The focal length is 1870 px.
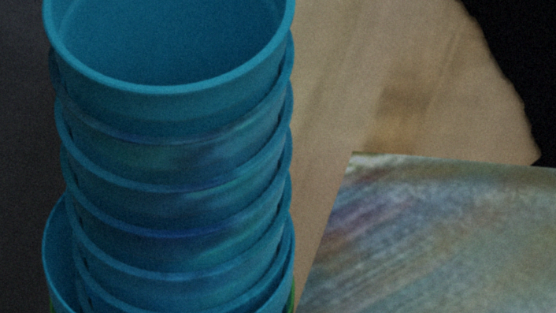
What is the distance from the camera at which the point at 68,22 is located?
577mm

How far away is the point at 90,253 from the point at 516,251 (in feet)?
0.51

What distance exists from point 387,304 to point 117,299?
0.10 m

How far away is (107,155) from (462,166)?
174mm

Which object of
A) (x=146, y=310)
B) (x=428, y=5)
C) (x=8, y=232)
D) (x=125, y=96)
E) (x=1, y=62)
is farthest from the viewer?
(x=1, y=62)

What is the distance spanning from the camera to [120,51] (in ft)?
2.00

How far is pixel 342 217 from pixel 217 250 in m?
0.10

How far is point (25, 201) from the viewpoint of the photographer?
2216 millimetres

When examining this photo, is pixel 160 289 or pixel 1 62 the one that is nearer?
pixel 160 289

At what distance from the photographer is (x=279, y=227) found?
2.018ft

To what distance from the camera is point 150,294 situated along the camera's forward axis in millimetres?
612

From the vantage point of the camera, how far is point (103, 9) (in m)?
0.59

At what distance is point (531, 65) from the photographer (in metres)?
1.01

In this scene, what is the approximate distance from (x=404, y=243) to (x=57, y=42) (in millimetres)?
176

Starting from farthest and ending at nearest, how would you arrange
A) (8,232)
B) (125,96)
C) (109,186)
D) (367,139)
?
1. (8,232)
2. (367,139)
3. (109,186)
4. (125,96)

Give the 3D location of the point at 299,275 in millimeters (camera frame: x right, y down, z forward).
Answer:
(11, 59, 928)

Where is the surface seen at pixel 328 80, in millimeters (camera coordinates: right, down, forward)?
(27, -41, 1013)

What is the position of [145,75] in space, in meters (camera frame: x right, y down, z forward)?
(-0.044, -0.027, 0.624)

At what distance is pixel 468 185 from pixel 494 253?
35 millimetres

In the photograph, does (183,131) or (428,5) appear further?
(428,5)

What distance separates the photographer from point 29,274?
214.4 centimetres

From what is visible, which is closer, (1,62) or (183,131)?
(183,131)

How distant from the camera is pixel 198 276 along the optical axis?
60.2 centimetres
